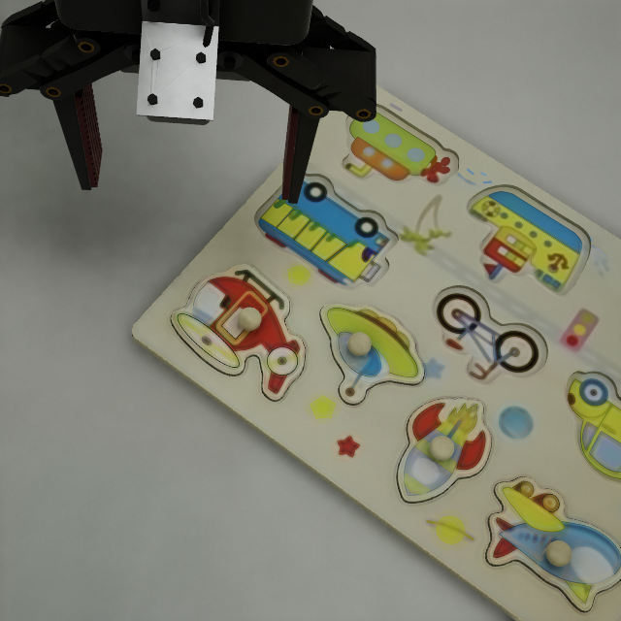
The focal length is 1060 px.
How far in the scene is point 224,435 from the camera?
57.2cm

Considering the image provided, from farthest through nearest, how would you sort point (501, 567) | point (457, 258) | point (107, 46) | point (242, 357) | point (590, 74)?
point (590, 74) > point (457, 258) > point (242, 357) > point (501, 567) > point (107, 46)

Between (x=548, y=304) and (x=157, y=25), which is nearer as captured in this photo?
(x=157, y=25)

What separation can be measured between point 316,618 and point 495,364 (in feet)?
0.569

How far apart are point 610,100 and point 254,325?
0.951 feet

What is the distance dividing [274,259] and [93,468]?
0.156m

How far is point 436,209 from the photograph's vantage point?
636 millimetres

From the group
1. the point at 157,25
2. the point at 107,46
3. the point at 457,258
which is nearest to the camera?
the point at 157,25

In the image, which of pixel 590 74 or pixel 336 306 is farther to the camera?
pixel 590 74

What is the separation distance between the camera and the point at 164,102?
0.374m

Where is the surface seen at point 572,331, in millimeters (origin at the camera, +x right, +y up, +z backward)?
(151, -12, -607)

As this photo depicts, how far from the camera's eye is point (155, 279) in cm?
60.9

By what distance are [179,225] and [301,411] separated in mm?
138

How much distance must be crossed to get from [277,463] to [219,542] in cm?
5.2

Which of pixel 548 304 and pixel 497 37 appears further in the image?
pixel 497 37

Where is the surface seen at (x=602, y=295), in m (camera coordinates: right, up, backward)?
(0.171, 0.009, -0.619)

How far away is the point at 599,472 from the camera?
575mm

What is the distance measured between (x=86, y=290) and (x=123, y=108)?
0.419 ft

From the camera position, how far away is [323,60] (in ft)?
1.434

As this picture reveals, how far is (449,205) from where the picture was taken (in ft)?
2.092

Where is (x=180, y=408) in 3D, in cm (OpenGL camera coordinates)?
(-7.1, -5.4, -57.6)

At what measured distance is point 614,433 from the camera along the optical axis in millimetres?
586

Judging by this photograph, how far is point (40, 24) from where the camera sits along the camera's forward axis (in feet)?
1.418
